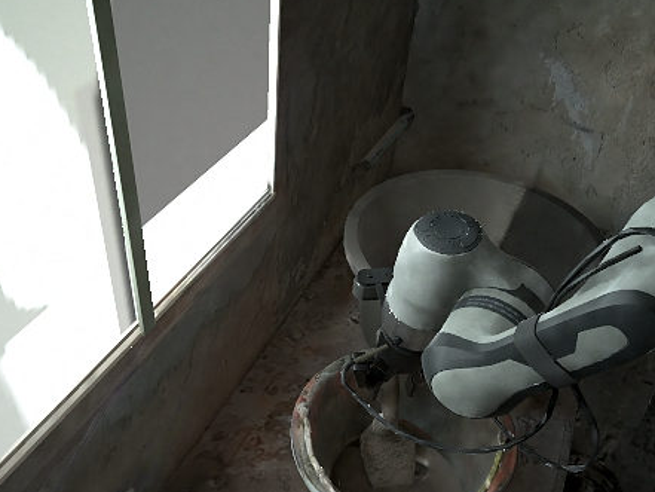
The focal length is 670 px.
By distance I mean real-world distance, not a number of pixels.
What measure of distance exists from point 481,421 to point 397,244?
1.698 feet

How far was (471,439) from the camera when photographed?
38.56 inches

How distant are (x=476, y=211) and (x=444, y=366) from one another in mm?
788

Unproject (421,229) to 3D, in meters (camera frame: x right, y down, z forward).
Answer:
(0.100, -0.017, 0.711)

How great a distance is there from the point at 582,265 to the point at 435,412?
0.53m

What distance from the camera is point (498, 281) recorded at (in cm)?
70.1

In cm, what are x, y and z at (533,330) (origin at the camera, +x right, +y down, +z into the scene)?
(17.9, 7.3, 59.0)

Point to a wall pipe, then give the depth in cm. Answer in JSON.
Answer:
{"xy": [364, 168], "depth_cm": 143.8}

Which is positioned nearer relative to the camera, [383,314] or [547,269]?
[383,314]

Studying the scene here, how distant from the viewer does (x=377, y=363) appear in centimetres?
88.7

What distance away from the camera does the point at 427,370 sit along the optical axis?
684 millimetres

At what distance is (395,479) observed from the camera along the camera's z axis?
101.1 cm

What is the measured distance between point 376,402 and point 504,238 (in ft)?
1.74

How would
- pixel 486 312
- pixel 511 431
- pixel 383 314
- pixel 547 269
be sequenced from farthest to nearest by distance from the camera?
pixel 547 269 → pixel 511 431 → pixel 383 314 → pixel 486 312

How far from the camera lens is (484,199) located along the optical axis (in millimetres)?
1382

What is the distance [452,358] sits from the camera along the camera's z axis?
0.65 m

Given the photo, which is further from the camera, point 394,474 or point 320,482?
point 394,474

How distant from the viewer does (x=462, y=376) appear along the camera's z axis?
0.65 metres
